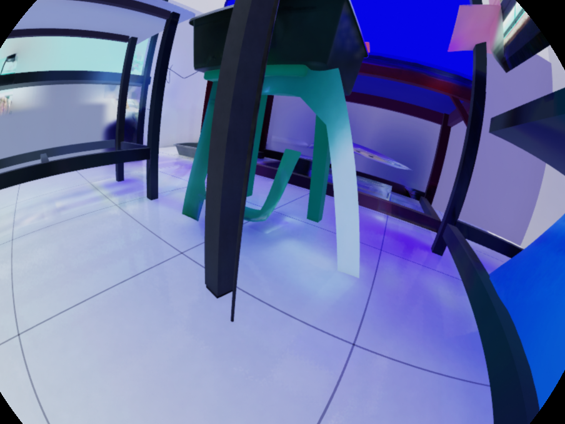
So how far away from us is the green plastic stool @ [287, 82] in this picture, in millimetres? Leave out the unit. 456
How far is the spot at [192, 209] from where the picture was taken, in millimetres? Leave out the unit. 654
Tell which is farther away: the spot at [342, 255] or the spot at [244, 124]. spot at [342, 255]
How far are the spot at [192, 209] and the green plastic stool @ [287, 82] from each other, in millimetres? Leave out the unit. 455
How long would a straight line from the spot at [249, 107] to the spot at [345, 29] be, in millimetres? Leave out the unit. 362
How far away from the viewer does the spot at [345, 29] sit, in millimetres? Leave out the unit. 391
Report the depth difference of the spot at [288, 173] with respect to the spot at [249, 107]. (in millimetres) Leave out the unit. 277
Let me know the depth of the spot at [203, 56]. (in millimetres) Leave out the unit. 504
